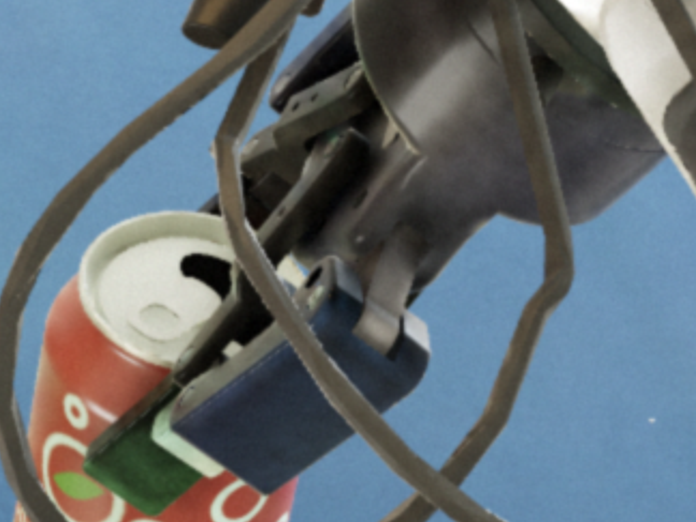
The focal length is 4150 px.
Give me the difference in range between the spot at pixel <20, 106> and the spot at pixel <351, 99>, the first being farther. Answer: 35 cm.
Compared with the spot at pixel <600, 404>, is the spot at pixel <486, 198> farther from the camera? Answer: No.
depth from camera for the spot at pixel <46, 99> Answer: 126 cm.
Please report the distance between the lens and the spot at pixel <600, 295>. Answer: 124 cm.
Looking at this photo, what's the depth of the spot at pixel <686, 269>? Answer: 126 cm.
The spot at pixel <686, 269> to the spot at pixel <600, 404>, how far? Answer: 7 cm.
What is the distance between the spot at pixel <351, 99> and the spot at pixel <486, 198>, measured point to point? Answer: 6 cm.
